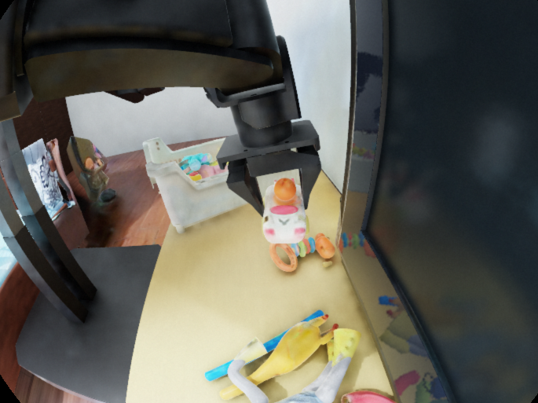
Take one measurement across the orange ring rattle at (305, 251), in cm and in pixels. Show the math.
True span ≈ 10.8 cm
Edge pixels: (271, 259), (333, 246)
Apparent span = √((333 - 271)² + (259 - 246)²) = 63 px
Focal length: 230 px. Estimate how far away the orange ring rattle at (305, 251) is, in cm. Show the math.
Depth = focal length · true span / apparent span = 230 · 10.8 / 63 = 39.4 cm
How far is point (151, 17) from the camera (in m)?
0.06
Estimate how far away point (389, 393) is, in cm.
17.2
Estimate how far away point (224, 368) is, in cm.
20.9
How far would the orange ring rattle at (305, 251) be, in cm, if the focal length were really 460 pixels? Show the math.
Depth = focal length · true span / apparent span = 460 · 10.8 / 63 = 78.9 cm
